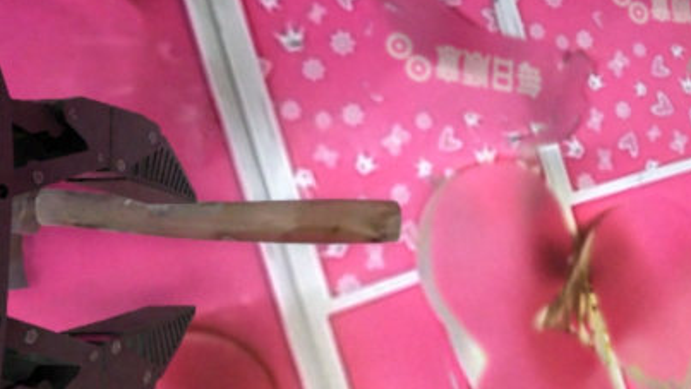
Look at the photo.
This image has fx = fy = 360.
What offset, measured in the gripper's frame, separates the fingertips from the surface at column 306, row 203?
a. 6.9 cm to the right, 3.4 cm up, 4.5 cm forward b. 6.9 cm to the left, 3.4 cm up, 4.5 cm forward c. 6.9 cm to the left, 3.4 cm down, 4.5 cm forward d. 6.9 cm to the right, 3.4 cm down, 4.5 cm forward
a.
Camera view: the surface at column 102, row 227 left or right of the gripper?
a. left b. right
a.
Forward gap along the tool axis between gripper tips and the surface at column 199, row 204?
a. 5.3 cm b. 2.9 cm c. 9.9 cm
b.
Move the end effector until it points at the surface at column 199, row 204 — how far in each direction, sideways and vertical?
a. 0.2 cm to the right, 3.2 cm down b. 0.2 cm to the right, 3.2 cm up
b.
